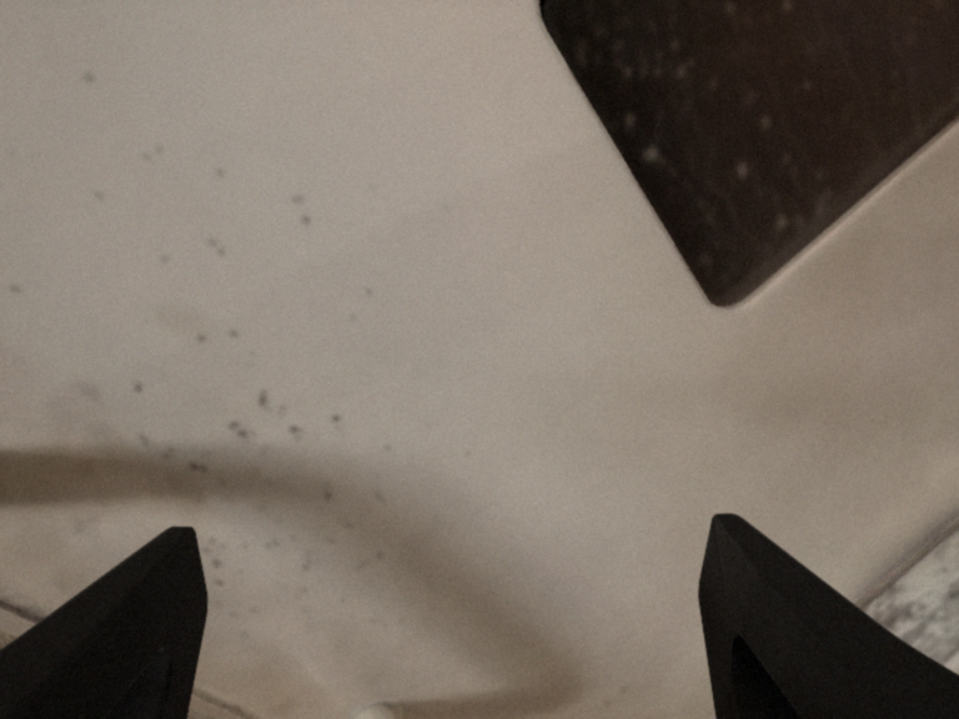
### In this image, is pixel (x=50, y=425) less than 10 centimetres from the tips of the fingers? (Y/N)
Y

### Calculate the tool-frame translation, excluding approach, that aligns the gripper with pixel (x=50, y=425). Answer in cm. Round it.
7 left, 1 down

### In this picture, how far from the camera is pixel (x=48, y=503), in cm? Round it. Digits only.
17

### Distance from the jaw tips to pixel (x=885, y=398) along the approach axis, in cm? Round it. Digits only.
13

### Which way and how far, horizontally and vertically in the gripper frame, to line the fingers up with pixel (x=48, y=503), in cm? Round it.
8 left, 3 down

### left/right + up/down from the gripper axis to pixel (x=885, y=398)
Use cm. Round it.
12 right, 6 down

